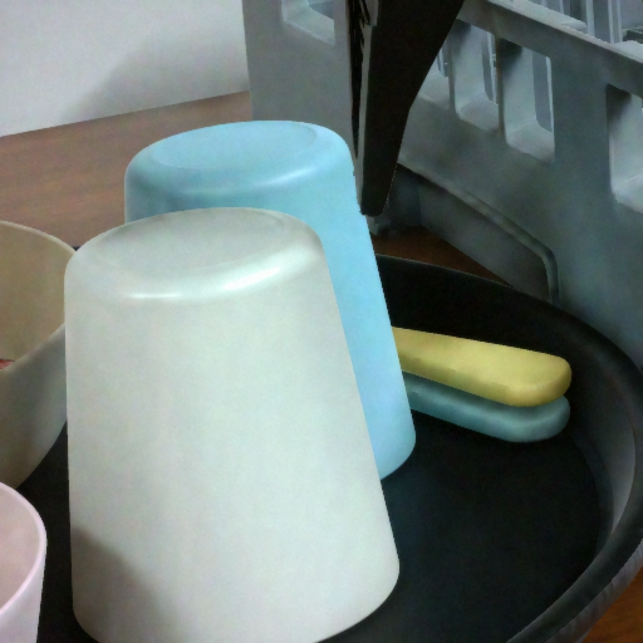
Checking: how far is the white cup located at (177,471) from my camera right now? The depth is 46.5 cm.
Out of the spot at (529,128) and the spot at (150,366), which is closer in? The spot at (150,366), by the look of it.
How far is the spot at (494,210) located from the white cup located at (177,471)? roughly 21.2 cm
